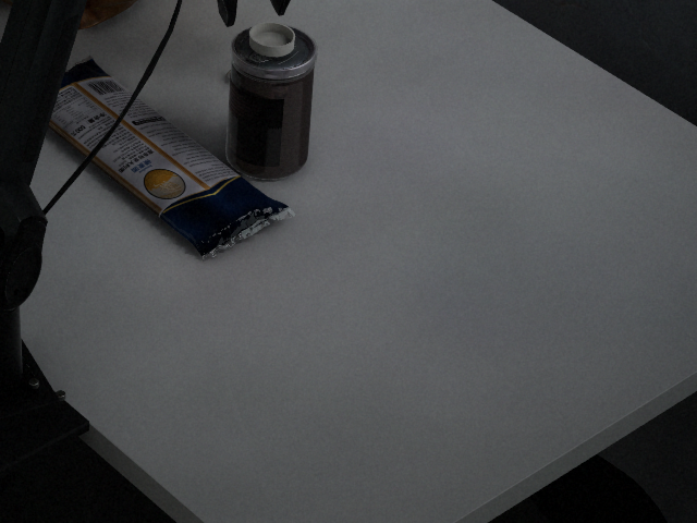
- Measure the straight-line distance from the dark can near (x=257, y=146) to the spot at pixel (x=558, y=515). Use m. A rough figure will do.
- 0.9 meters
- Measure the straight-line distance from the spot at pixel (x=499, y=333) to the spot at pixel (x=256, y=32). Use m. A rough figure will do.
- 0.3 meters
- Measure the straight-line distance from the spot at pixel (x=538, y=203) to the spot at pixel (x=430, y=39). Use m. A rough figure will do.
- 0.3 meters
